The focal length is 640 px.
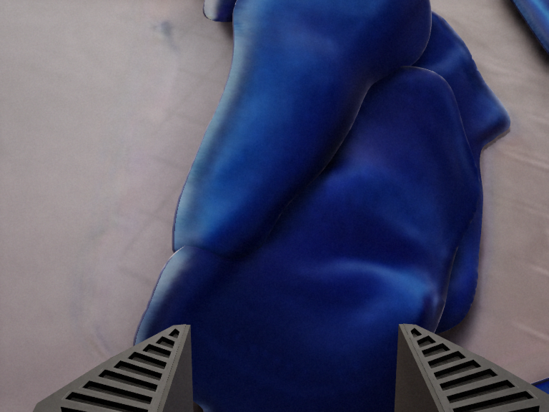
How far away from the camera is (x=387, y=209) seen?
30.3 centimetres

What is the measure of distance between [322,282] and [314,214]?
0.037m

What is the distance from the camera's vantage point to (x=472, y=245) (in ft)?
1.093

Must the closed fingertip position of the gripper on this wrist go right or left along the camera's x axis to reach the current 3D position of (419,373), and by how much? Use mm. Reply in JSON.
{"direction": "right", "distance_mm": 27}

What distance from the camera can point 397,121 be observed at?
34.4 cm

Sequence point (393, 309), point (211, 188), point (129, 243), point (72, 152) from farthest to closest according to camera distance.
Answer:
point (72, 152) > point (129, 243) > point (211, 188) > point (393, 309)

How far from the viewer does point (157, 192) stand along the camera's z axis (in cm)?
36.5

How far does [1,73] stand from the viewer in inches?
16.73

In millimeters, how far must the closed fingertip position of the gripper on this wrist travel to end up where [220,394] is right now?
108

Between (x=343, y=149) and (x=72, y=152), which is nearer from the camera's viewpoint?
(x=343, y=149)

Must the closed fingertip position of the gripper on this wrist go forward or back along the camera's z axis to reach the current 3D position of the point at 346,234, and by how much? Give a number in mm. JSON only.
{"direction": "forward", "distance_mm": 119}

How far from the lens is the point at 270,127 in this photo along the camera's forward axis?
11.84 inches

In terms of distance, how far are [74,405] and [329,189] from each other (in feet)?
0.636

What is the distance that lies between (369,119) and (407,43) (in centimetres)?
6.0

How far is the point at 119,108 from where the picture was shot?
406 millimetres

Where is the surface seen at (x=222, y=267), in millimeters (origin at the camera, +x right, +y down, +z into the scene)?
(-22, 26, 273)

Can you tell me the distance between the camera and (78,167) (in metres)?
0.377

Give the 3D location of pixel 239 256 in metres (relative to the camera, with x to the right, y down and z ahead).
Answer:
(-0.015, 0.022, 0.277)

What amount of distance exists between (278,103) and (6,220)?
0.165 m

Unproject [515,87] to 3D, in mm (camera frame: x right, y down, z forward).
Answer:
(153, -75, 410)

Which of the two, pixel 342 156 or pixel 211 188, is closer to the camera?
pixel 211 188

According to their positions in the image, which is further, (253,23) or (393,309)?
(253,23)

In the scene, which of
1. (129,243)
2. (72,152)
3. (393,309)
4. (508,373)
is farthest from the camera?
(72,152)

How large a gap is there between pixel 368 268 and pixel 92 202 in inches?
6.57

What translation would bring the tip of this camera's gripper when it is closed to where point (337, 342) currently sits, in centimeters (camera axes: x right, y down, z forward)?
(2.0, 1.3, 9.1)

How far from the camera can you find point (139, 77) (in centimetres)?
42.3

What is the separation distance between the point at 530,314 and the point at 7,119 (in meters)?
0.321
